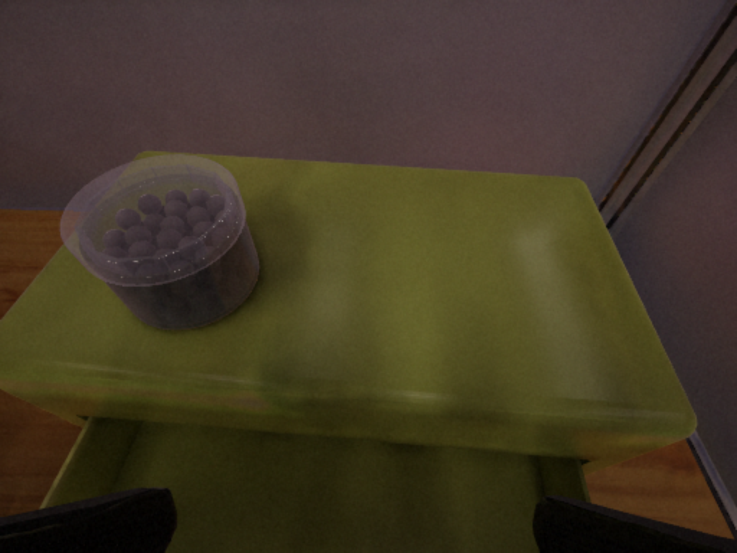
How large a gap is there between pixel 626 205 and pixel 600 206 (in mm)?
31

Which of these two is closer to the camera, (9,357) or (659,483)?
(9,357)

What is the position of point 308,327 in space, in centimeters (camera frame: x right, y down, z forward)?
(-2.5, 2.1, 15.0)

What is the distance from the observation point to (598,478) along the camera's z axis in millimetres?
288

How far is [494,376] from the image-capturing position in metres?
0.138

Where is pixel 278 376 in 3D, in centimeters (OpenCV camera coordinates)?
(-3.4, 3.8, 13.6)

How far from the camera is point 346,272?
0.551 feet

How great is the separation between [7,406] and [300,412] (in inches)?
13.33

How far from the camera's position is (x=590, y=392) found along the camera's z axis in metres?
0.135

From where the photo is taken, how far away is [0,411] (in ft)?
1.020

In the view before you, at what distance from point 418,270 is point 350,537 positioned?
144mm

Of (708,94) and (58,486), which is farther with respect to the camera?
(708,94)

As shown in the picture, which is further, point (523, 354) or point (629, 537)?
point (523, 354)

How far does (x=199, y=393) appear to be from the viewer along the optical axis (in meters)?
0.137

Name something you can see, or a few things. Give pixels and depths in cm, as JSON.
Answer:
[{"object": "round jar", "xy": [192, 304], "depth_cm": 13.5}]

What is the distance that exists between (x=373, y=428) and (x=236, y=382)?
0.060m

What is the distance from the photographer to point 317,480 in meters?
0.204

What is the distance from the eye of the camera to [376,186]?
208 millimetres
